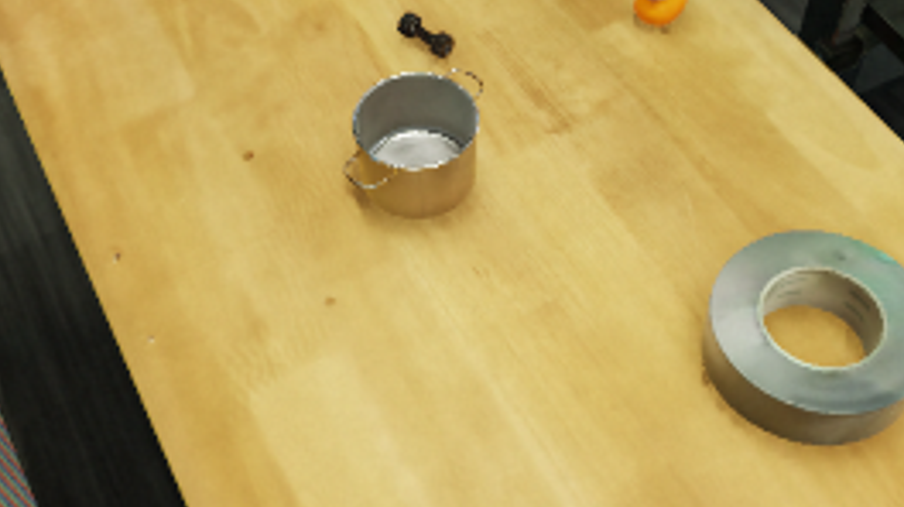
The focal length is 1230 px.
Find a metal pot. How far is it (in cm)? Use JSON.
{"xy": [395, 114], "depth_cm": 97.3}
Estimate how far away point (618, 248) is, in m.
0.906
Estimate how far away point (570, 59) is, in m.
1.019
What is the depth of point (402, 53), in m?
1.046
